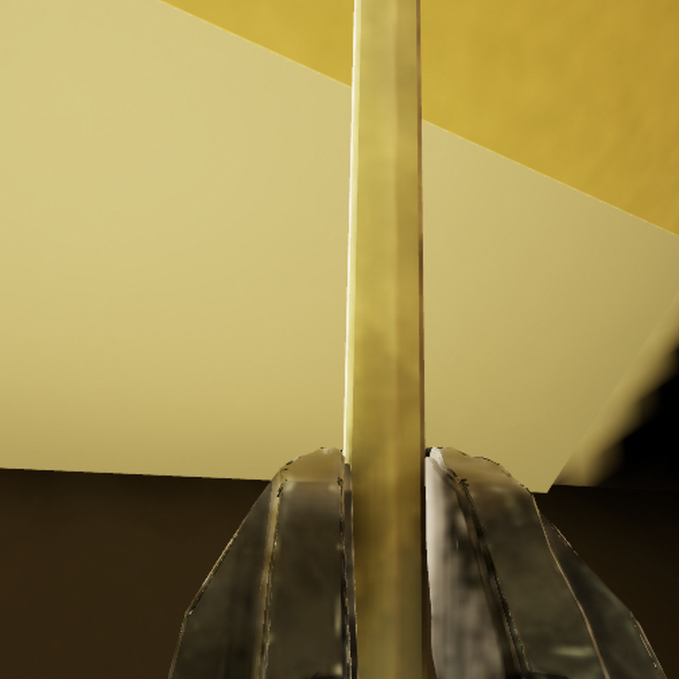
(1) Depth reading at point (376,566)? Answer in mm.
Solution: 88 mm.
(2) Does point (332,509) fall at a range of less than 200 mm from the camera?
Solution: Yep.
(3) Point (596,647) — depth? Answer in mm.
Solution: 54 mm.
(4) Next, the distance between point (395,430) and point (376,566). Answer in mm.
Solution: 17 mm.
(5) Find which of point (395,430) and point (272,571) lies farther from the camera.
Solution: Point (395,430).
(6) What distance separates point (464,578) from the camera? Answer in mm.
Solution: 69 mm.
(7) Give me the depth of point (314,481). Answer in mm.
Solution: 75 mm.
